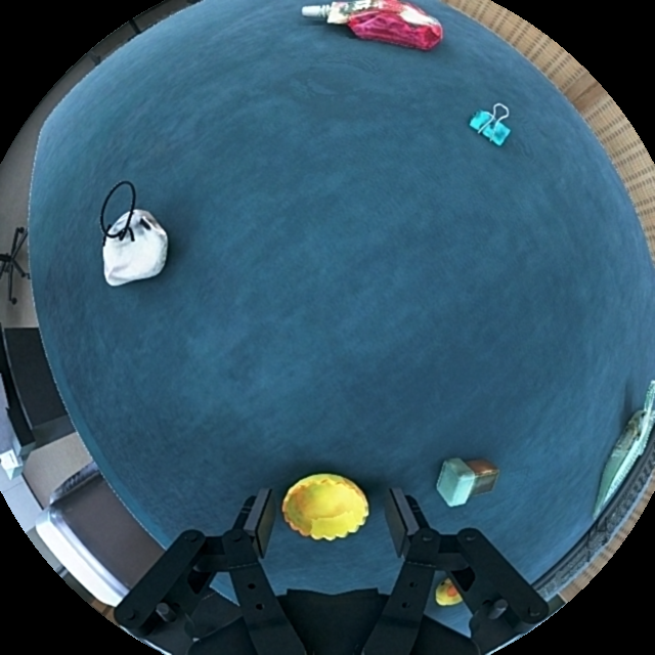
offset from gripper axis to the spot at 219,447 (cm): 6.5 to the left, 2.8 up
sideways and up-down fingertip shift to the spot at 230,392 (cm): 5.4 to the left, 6.3 up
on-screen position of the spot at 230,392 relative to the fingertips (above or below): above
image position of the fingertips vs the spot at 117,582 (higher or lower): higher
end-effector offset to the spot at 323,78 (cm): 0.4 to the left, 28.6 up, 0.9 forward
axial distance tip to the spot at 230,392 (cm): 1.0
